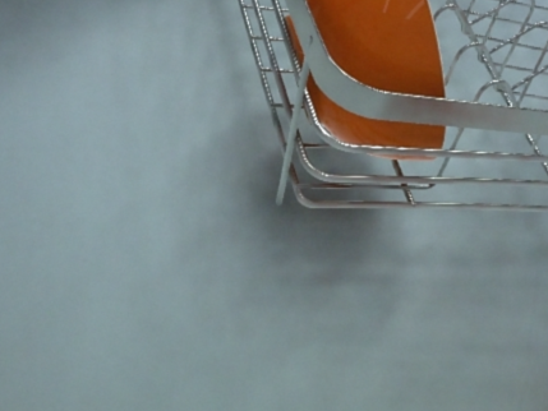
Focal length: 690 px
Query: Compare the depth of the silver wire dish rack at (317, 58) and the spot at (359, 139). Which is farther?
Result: The spot at (359, 139).
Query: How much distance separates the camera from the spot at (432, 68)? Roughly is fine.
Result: 29cm.
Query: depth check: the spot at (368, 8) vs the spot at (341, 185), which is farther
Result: The spot at (341, 185).
